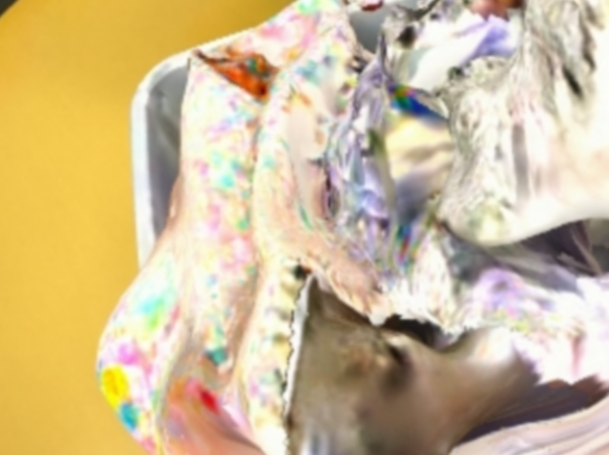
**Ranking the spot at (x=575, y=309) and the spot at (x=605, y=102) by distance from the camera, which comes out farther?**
spot at (x=575, y=309)

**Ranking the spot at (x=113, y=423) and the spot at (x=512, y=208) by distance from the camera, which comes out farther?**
spot at (x=113, y=423)

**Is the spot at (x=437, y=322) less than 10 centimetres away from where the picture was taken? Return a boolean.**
false

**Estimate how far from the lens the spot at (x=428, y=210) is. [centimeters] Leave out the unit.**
18.8

